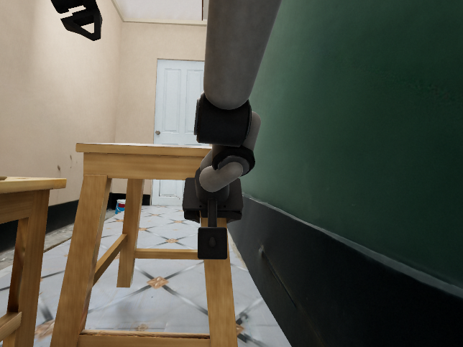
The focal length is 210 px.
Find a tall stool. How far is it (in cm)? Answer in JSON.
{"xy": [122, 162], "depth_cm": 42.4}
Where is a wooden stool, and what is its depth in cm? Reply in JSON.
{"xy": [26, 201], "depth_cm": 46.0}
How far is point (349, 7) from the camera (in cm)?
47.9
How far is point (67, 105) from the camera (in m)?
1.720
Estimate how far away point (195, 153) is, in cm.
42.1
